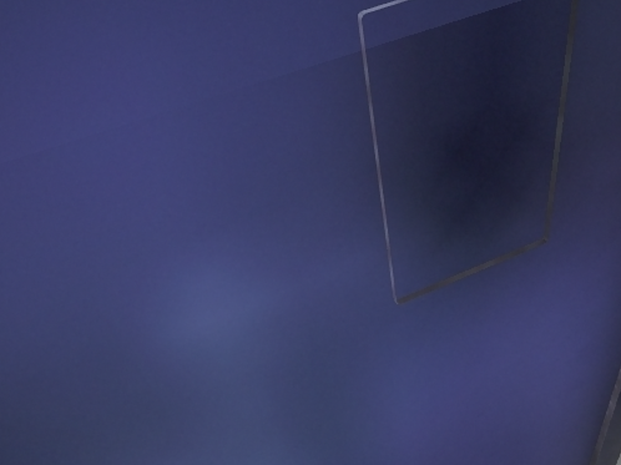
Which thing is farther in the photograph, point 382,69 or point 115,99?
point 382,69

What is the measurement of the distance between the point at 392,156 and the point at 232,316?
0.08 meters

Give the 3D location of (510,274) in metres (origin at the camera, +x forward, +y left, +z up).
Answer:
(0.249, -0.092, -0.020)

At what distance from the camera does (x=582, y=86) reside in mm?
201

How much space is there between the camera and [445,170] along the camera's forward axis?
200 millimetres

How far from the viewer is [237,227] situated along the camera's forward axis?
0.596ft

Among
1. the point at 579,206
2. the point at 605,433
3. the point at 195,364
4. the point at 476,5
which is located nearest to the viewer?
the point at 476,5

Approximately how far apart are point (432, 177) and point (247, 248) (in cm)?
7.2

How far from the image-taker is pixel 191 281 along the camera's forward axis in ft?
0.61

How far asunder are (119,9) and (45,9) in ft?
0.05

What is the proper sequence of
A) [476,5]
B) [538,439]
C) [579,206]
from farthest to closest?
[538,439]
[579,206]
[476,5]

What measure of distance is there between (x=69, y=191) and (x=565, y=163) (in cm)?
18.4

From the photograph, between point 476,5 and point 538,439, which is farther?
point 538,439

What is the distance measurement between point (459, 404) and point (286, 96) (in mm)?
211

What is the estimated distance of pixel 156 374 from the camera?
0.673 feet

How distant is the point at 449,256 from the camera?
0.23 metres

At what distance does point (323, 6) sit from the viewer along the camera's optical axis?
0.15 m

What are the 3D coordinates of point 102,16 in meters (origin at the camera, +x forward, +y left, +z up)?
(0.135, 0.050, 0.052)

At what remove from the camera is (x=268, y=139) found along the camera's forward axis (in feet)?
0.55

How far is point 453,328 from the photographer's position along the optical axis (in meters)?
0.26

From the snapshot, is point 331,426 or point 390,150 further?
point 331,426

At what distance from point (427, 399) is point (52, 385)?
0.18 meters

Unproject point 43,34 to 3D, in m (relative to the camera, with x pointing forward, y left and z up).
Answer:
(0.132, 0.063, 0.047)
